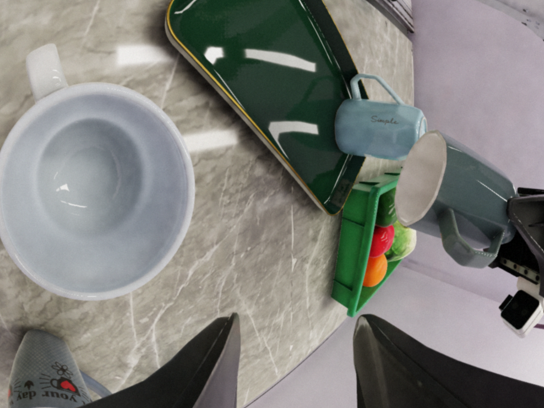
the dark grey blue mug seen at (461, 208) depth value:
13.6 cm
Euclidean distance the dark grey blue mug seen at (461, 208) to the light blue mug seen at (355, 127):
18.7 cm
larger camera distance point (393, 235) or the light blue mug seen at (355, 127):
point (393, 235)
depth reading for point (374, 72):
37.3 cm
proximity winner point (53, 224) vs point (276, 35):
point (53, 224)
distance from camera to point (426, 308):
55.9 cm
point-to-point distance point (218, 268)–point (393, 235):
35.1 cm
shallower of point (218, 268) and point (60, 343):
point (60, 343)
